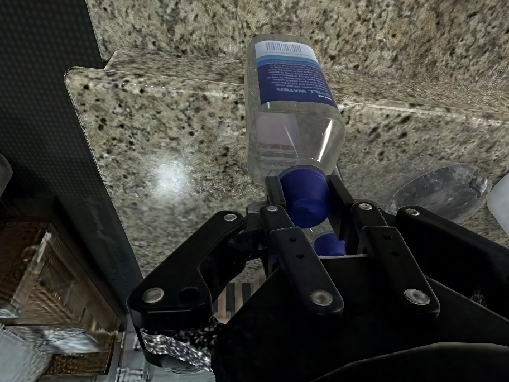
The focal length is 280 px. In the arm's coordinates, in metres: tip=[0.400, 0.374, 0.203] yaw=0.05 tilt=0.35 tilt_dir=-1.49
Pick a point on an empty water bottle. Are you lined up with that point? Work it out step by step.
Empty water bottle: pixel (280, 92)
Spot straight below the gripper: (274, 74)
Error right in the image ≈ -0.008 m (measured in the arm's xy plane; from this camera angle, the point appears right of the landing spot)
Error up in the image ≈ 0.035 m (measured in the arm's xy plane; from this camera angle, the point appears below the landing spot)
Image right, in the arm's axes = (cos(yaw), sin(yaw)) = (cos(0.05), sin(0.05)) = (0.999, 0.050)
Image up, in the arm's axes = (-sin(yaw), cos(yaw)) = (-0.050, 0.999)
Move = error right × image right + error up × image up = -0.008 × (0.999, 0.050) + 0.035 × (-0.050, 0.999) = (-0.010, 0.035) m
Target = tip + move = (0.400, 0.374) + (-0.010, 0.035) = (0.390, 0.409) m
Distance to move = √((-0.010)² + 0.035²) = 0.036 m
Lined up (within 0.02 m)? 0.036 ≥ 0.02, so no
